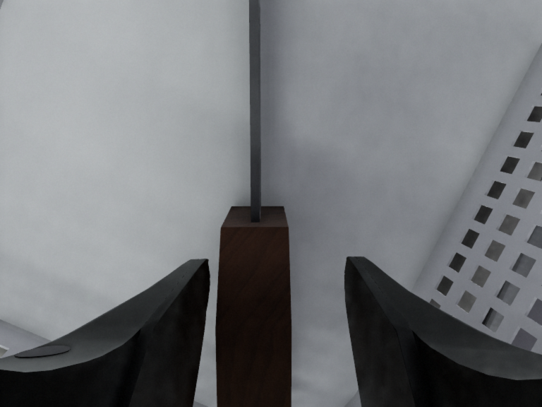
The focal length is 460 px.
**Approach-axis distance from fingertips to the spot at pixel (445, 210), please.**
Close to 4.0 centimeters.

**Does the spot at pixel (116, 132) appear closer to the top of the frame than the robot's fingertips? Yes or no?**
Yes.

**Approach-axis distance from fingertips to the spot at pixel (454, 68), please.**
Close to 7.9 centimeters.

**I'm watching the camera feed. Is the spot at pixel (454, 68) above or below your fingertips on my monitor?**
In the picture, the spot at pixel (454, 68) is above the fingertips.

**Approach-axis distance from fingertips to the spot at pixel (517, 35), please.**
Close to 8.7 centimeters.

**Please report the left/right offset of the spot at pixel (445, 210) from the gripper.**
Should be 7.1 centimeters right.

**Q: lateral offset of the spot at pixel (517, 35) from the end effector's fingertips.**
Roughly 9.5 centimeters right.

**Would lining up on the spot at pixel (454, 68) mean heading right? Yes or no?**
Yes.

